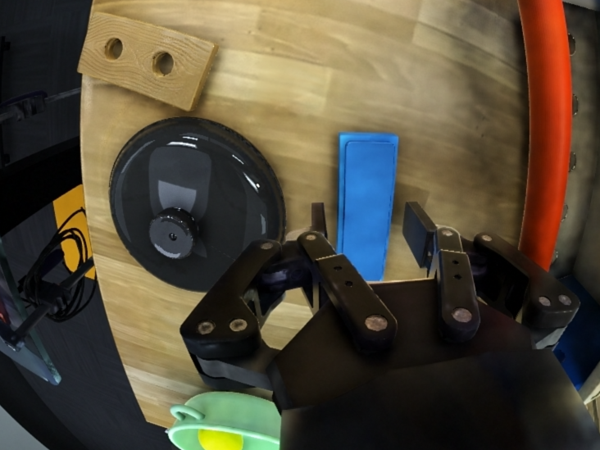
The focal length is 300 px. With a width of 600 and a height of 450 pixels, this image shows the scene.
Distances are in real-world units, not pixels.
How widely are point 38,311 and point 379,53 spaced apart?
489 millimetres

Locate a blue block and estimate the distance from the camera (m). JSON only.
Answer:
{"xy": [357, 236], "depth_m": 0.172}

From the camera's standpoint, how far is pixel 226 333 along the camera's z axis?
0.079 meters

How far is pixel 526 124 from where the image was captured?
0.476 feet

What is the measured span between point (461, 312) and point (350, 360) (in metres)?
0.035

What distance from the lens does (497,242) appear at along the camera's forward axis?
0.111m

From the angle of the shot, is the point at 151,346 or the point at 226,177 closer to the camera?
the point at 226,177

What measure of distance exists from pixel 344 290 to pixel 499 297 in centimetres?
7.6

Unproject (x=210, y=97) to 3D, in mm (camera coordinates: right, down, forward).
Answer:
(-50, -71, 150)

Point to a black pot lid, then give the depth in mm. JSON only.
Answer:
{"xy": [198, 208], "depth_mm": 163}

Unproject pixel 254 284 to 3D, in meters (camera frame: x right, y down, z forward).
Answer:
(-0.016, 0.021, 0.104)

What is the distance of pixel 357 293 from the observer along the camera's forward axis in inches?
3.36

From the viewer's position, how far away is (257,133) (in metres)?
0.160

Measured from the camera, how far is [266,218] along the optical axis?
0.551ft

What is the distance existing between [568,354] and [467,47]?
0.679 feet

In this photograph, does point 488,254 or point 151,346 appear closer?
point 488,254

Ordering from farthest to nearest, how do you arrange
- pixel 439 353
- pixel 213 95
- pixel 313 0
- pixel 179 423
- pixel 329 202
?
pixel 179 423 → pixel 329 202 → pixel 213 95 → pixel 313 0 → pixel 439 353

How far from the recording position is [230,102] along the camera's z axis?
15.2cm

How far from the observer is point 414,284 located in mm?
97
